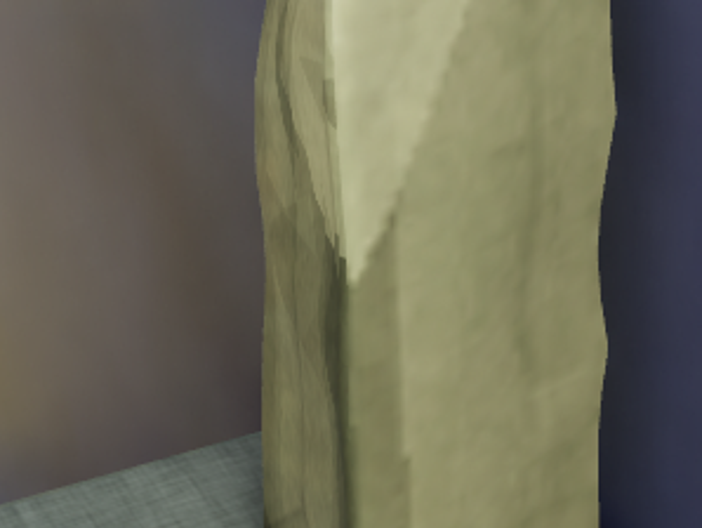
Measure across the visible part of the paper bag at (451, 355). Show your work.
True size: about 14.4 cm
Endpoints: (263, 355), (607, 355)
Size in the image = 607 - 263 = 344 px
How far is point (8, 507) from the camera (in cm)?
125.8
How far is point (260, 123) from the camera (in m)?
1.089
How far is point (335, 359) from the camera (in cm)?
105.5
